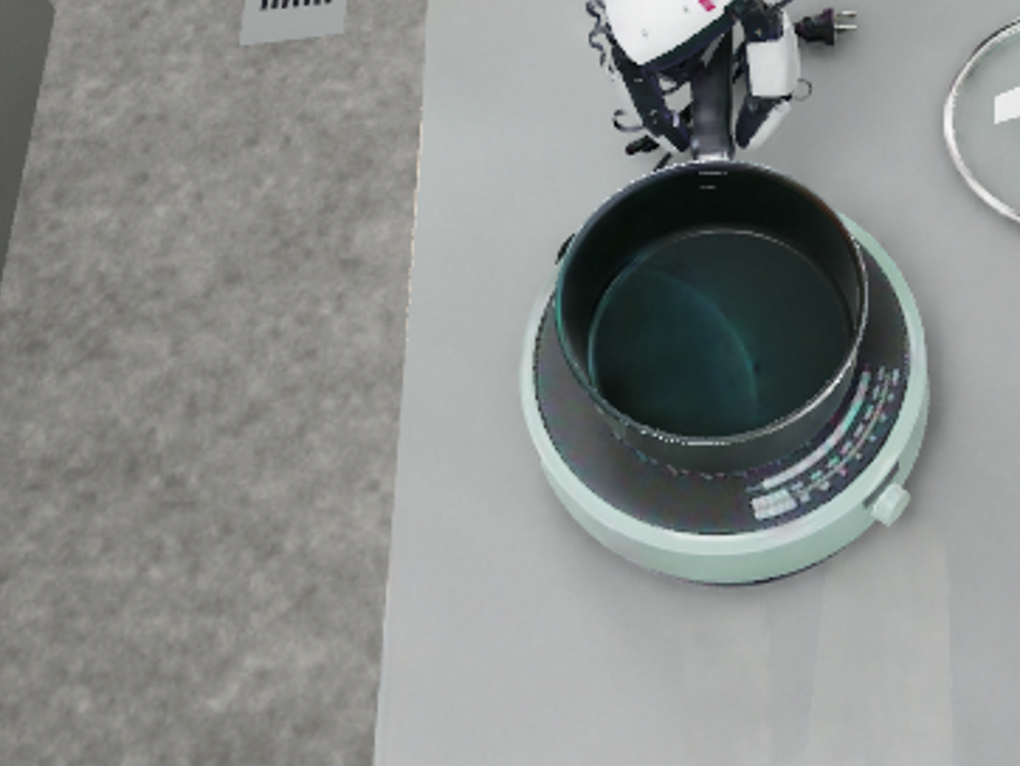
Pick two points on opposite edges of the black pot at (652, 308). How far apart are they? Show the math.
Real size: about 19.1 cm
Opposite edges: (563, 357), (825, 202)
Size in the image = sqrt((825 - 563)^2 + (357 - 202)^2) = 304 px
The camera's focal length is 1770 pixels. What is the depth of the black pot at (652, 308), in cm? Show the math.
Distance from the camera = focal length * real size / size in the image = 1770 * 19.1 / 304 = 111.2 cm
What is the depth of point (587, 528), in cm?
117.4
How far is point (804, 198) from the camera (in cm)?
111.2
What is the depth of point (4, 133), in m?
2.322
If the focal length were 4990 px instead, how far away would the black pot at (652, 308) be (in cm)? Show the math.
Distance from the camera = focal length * real size / size in the image = 4990 * 19.1 / 304 = 313.5 cm
